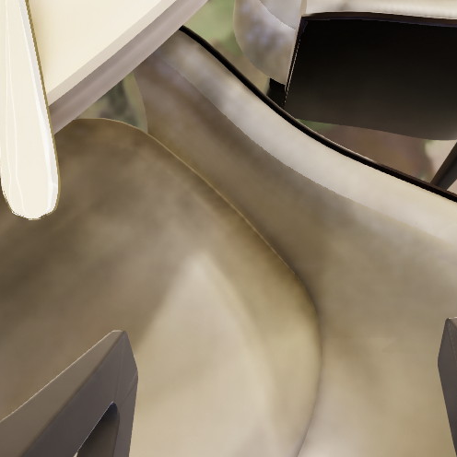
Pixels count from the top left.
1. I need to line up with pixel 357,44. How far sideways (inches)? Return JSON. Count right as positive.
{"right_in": 3.1}
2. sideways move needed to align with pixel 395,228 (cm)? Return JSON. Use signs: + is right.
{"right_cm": 7.9}
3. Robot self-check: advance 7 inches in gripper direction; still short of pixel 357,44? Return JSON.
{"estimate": true}
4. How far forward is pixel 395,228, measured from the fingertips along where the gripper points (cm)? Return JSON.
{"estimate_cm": 21.2}
